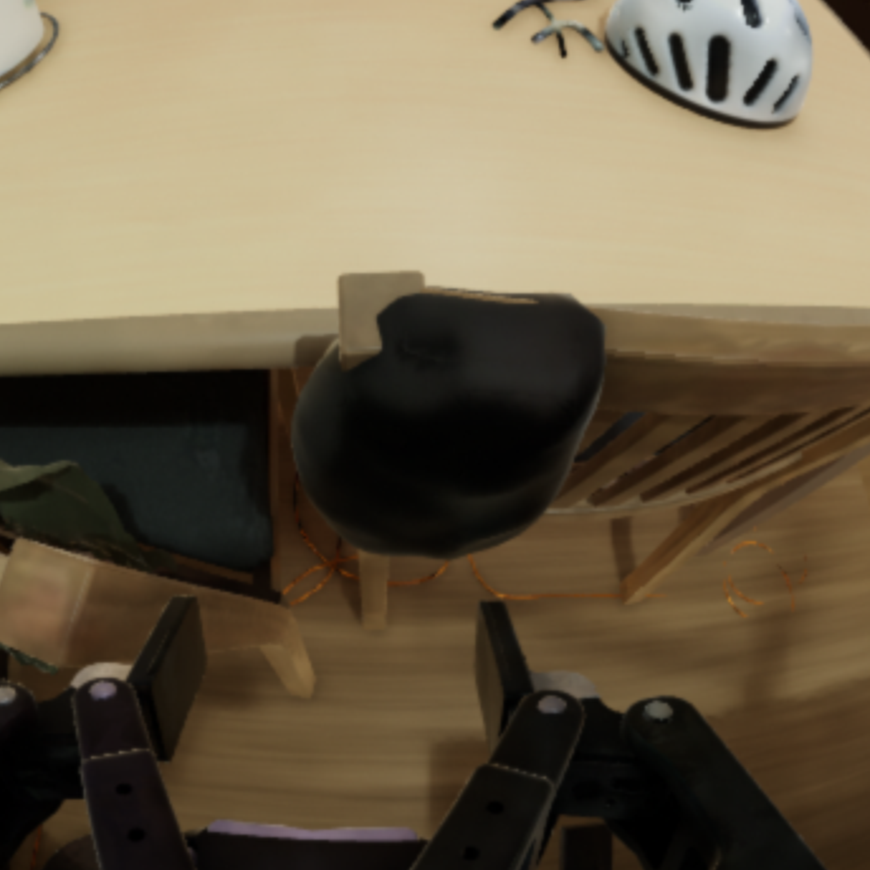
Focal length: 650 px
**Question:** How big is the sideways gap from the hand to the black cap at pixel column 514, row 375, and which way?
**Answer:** 2.2 in right to line up with the black cap.

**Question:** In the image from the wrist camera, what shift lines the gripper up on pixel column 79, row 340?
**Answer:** Just 6.4 in left and 1.7 in up.

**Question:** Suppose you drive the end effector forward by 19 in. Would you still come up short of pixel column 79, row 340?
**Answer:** No.

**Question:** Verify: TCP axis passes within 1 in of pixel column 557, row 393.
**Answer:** No.

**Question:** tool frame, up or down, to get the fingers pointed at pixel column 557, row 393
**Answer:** For pointing at pixel column 557, row 393, the required vertical shift in the gripper's frame is up.

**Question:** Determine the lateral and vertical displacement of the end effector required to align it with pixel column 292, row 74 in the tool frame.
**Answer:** Needs 2.4 in left and 9.1 in up to point at pixel column 292, row 74.

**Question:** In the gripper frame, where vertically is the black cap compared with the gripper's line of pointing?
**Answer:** Moving 1.9 in up aligns it.

